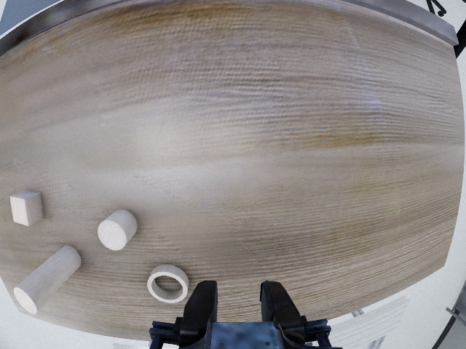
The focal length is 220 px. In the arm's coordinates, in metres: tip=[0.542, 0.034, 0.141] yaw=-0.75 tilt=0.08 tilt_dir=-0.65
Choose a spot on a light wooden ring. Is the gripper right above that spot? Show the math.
Light wooden ring: pixel (154, 274)
Spot straight below the gripper: (231, 248)
Error right in the picture ≈ -0.076 m
Error up in the picture ≈ -0.022 m
Picture right, in the arm's axes = (cos(yaw), sin(yaw)) = (cos(-0.75), sin(-0.75)) = (0.732, -0.682)
Picture up, in the arm's axes = (-sin(yaw), cos(yaw)) = (0.682, 0.732)
Move = error right × picture right + error up × picture up = -0.076 × (0.732, -0.682) + (-0.022) × (0.682, 0.732) = (-0.071, 0.036) m
New position = tip + move = (0.542, 0.034) + (-0.071, 0.036) = (0.471, 0.070) m
Length of the move = √((-0.071)² + 0.036²) = 0.080 m
Lined up (within 0.02 m)? 0.080 ≥ 0.02, so no
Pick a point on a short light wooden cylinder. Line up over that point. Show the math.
Short light wooden cylinder: pixel (121, 225)
Spot straight below the gripper: (231, 248)
Error right in the picture ≈ -0.096 m
Error up in the picture ≈ 0.036 m
Picture right, in the arm's axes = (cos(yaw), sin(yaw)) = (cos(-0.75), sin(-0.75)) = (0.732, -0.682)
Picture up, in the arm's axes = (-sin(yaw), cos(yaw)) = (0.682, 0.732)
Move = error right × picture right + error up × picture up = -0.096 × (0.732, -0.682) + 0.036 × (0.682, 0.732) = (-0.046, 0.092) m
New position = tip + move = (0.542, 0.034) + (-0.046, 0.092) = (0.496, 0.126) m
Length of the move = √((-0.046)² + 0.092²) = 0.103 m
Lined up before moving (within 0.02 m)? 0.103 ≥ 0.02, so no
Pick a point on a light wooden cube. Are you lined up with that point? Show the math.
Light wooden cube: pixel (24, 214)
Spot straight below the gripper: (231, 248)
Error right in the picture ≈ -0.222 m
Error up in the picture ≈ 0.038 m
Picture right, in the arm's axes = (cos(yaw), sin(yaw)) = (cos(-0.75), sin(-0.75)) = (0.732, -0.682)
Picture up, in the arm's axes = (-sin(yaw), cos(yaw)) = (0.682, 0.732)
Move = error right × picture right + error up × picture up = -0.222 × (0.732, -0.682) + 0.038 × (0.682, 0.732) = (-0.137, 0.179) m
New position = tip + move = (0.542, 0.034) + (-0.137, 0.179) = (0.405, 0.213) m
Length of the move = √((-0.137)² + 0.179²) = 0.225 m
Lined up (within 0.02 m)? 0.225 ≥ 0.02, so no
